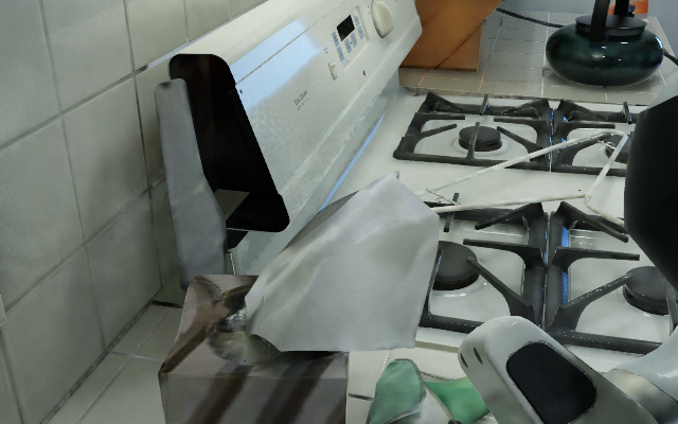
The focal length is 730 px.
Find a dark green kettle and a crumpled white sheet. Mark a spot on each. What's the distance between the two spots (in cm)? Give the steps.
Dark green kettle: at (637, 51), depth: about 129.2 cm
Crumpled white sheet: at (351, 270), depth: about 44.8 cm
Gap across the image: about 61.5 cm
Depth gap = 129.2 - 44.8 = 84.4 cm
Straight-line distance = sqrt(gap across the image^2 + depth gap^2) = sqrt(61.5^2 + 84.4^2) = 104.4 cm
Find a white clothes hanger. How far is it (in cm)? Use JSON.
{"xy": [582, 193], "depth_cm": 87.9}
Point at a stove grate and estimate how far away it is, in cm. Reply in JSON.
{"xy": [563, 125], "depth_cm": 111.5}
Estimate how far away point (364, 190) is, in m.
0.464
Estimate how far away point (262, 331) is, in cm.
44.0
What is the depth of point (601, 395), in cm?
25.8
